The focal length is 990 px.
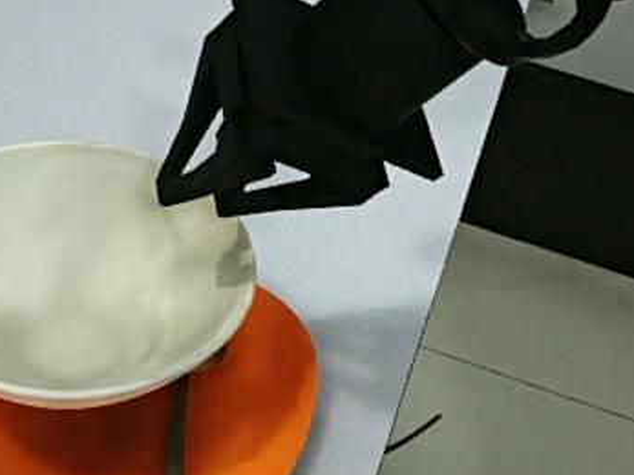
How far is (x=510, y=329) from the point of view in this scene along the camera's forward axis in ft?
5.620

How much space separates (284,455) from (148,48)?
38.7 cm

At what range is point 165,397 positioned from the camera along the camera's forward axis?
1.602ft

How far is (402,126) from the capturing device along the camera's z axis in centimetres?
41.4

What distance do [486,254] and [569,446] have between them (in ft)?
1.455

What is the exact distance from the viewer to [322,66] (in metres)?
0.372

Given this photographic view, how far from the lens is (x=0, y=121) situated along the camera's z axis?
0.639 meters

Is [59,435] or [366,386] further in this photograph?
[366,386]

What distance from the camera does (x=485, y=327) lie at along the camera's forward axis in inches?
67.09

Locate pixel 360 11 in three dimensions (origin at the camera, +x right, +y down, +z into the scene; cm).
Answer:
(1.6, -8.1, 36.0)

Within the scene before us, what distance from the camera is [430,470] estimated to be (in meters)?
1.445

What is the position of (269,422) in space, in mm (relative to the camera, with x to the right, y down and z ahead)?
(-23, 91, 482)

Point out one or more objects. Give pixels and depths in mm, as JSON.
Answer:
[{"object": "bowl", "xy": [37, 247], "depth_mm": 510}]

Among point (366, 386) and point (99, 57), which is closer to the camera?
point (366, 386)

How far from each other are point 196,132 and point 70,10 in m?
0.387

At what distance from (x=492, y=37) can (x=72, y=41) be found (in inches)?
18.32

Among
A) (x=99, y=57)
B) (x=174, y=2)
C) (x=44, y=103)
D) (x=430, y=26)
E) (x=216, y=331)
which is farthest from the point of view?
(x=174, y=2)

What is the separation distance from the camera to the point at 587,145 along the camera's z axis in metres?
1.755
